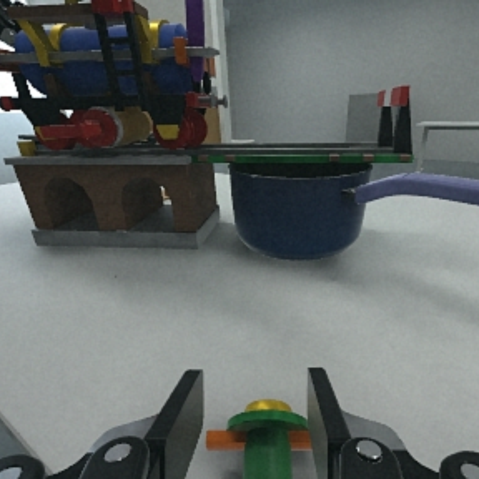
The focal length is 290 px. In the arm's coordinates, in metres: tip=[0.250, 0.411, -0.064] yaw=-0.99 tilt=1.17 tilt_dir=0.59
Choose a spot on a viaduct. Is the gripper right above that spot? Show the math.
Viaduct: pixel (108, 192)
Spot straight below the gripper: (258, 445)
Error right in the picture ≈ -0.180 m
Error up in the picture ≈ 0.249 m
Picture right, in the arm's axes = (cos(yaw), sin(yaw)) = (cos(-0.99), sin(-0.99)) = (0.549, -0.836)
Picture up, in the arm's axes = (-sin(yaw), cos(yaw)) = (0.836, 0.549)
Move = error right · picture right + error up · picture up = -0.180 · (0.549, -0.836) + 0.249 · (0.836, 0.549) = (0.109, 0.287) m
New position = tip + move = (0.250, 0.411) + (0.109, 0.287) = (0.359, 0.698) m
Distance to move = √(0.109² + 0.287²) = 0.307 m
Lined up (within 0.02 m)? 0.307 ≥ 0.02, so no
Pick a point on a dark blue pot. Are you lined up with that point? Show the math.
Dark blue pot: pixel (288, 205)
Spot straight below the gripper: (258, 445)
Error right in the picture ≈ 0.023 m
Error up in the picture ≈ 0.194 m
Picture right, in the arm's axes = (cos(yaw), sin(yaw)) = (cos(-0.99), sin(-0.99)) = (0.549, -0.836)
Picture up, in the arm's axes = (-sin(yaw), cos(yaw)) = (0.836, 0.549)
Move = error right · picture right + error up · picture up = 0.023 · (0.549, -0.836) + 0.194 · (0.836, 0.549) = (0.175, 0.087) m
New position = tip + move = (0.250, 0.411) + (0.175, 0.087) = (0.425, 0.498) m
Distance to move = √(0.175² + 0.087²) = 0.195 m
Lined up (within 0.02 m)? 0.195 ≥ 0.02, so no
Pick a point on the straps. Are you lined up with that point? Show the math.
Straps: pixel (70, 15)
Spot straight below the gripper: (258, 445)
Error right in the picture ≈ -0.165 m
Error up in the picture ≈ 0.230 m
Picture right, in the arm's axes = (cos(yaw), sin(yaw)) = (cos(-0.99), sin(-0.99)) = (0.549, -0.836)
Picture up, in the arm's axes = (-sin(yaw), cos(yaw)) = (0.836, 0.549)
Move = error right · picture right + error up · picture up = -0.165 · (0.549, -0.836) + 0.230 · (0.836, 0.549) = (0.102, 0.264) m
New position = tip + move = (0.250, 0.411) + (0.102, 0.264) = (0.352, 0.675) m
Distance to move = √(0.102² + 0.264²) = 0.283 m
Lined up (within 0.02 m)? 0.283 ≥ 0.02, so no
